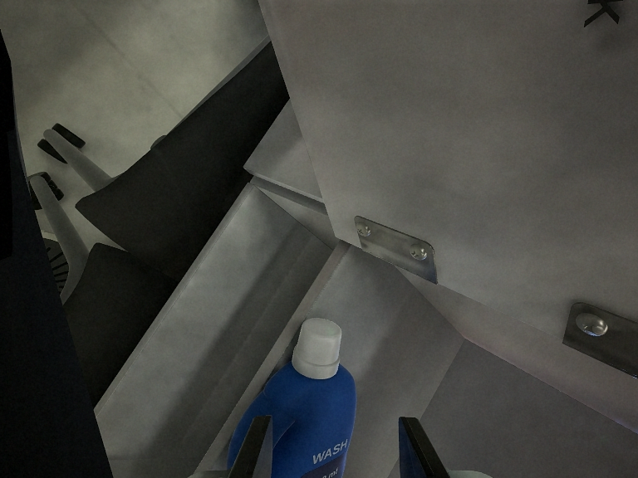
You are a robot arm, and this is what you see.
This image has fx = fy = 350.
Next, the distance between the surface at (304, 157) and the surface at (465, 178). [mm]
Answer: It's about 142 millimetres.
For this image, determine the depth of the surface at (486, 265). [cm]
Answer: Approximately 13 centimetres.
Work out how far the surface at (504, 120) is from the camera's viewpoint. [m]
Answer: The surface at (504, 120) sits about 0.09 metres away.
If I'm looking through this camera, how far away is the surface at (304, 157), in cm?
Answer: The surface at (304, 157) sits about 24 centimetres away.
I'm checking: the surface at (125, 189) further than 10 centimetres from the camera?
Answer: yes
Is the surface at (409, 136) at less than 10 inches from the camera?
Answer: yes
